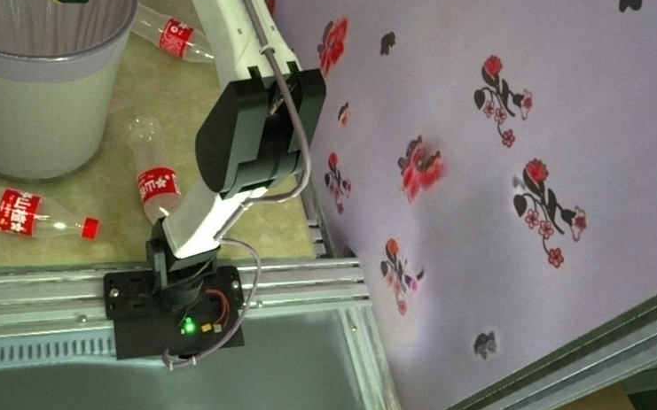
The surface at x=420, y=380 lies at roughly 88.0 cm from the camera.
The clear plastic bottle near x=162, y=181 lies at roughly 90.9 cm from the camera.
The surface at x=468, y=204 lies at roughly 79.4 cm from the camera.
